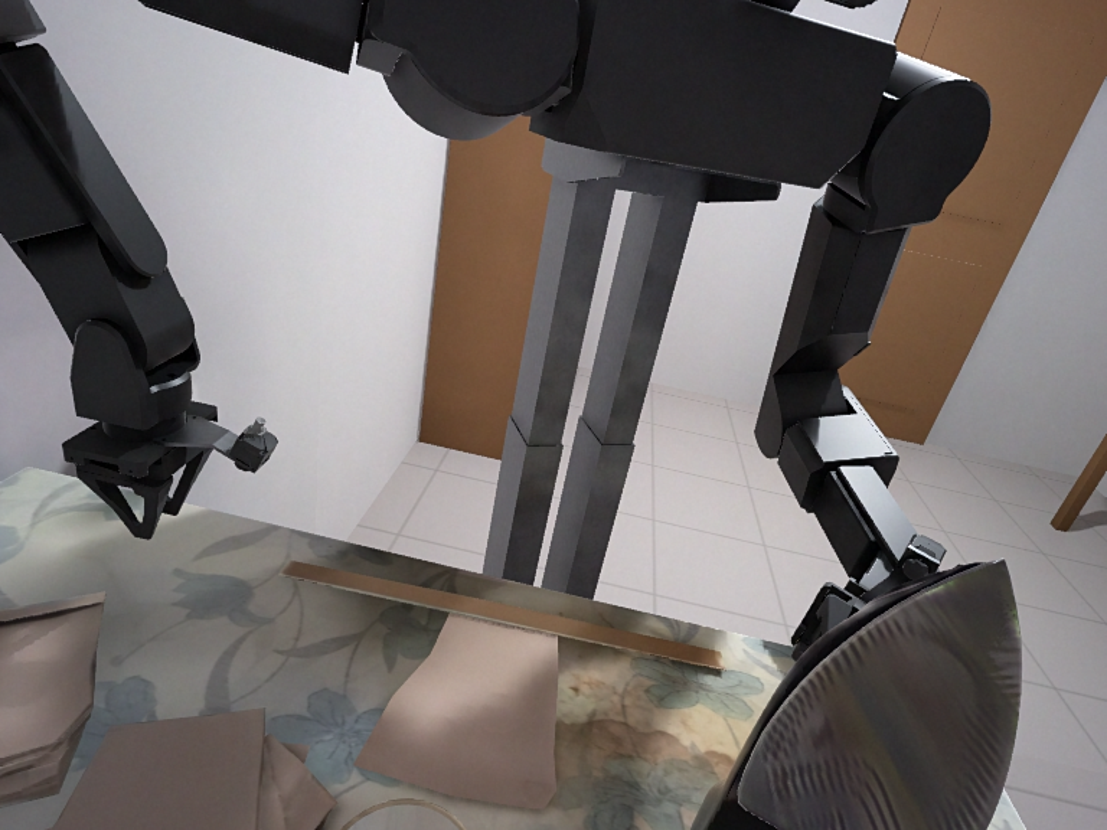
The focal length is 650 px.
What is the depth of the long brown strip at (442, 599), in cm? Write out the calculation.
Actual size ~ 45.3 cm
Opposite edges: (284, 566), (723, 660)
Size in the image = sqrt((723 - 284)**2 + (660 - 566)**2) = 449 px
Depth = focal length * actual size / size in the image = 650 * 45.3 / 449 = 65.6 cm
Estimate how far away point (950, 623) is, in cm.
35.2
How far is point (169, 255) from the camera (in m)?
0.89
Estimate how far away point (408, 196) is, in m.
1.80
